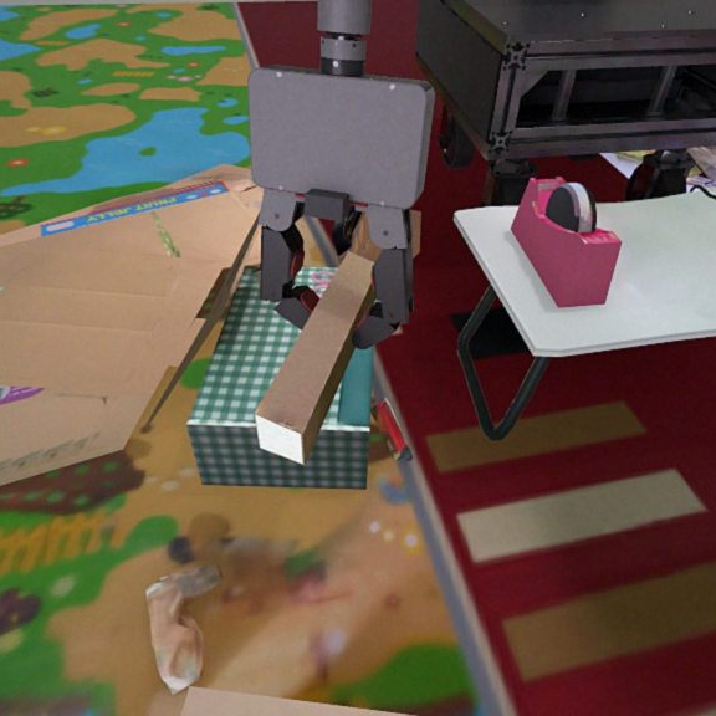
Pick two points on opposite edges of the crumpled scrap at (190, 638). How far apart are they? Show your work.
Physical span ≈ 12.2 cm
Edge pixels: (182, 569), (195, 681)
Span in the image = √((195 - 182)² + (681 - 569)²) = 113 px
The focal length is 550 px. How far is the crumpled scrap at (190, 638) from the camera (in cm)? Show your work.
Depth = focal length · physical span / span in the image = 550 · 12.2 / 113 = 59.4 cm
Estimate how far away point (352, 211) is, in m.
0.954
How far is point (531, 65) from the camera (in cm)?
81.9
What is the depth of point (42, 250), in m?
1.066
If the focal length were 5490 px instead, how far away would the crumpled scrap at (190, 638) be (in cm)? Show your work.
Depth = focal length · physical span / span in the image = 5490 · 12.2 / 113 = 592.7 cm
